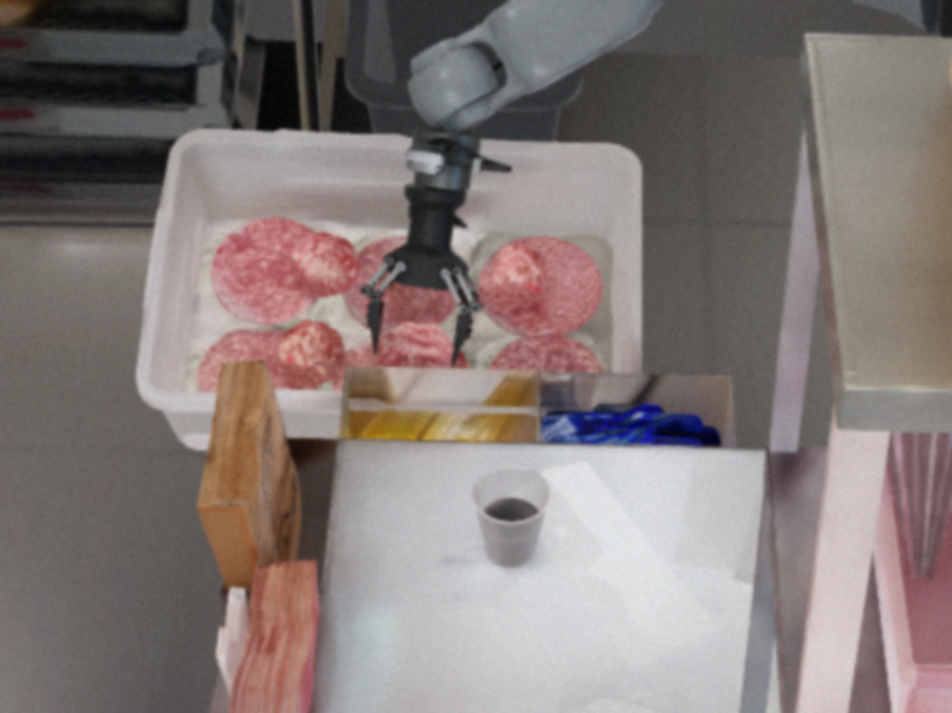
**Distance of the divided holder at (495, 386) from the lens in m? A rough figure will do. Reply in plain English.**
From the look of it, the divided holder at (495, 386) is 2.4 metres from the camera.

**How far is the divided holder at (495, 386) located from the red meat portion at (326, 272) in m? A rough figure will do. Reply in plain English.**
From the divided holder at (495, 386) to the red meat portion at (326, 272) it is 0.3 metres.

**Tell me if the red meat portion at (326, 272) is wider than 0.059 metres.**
Yep

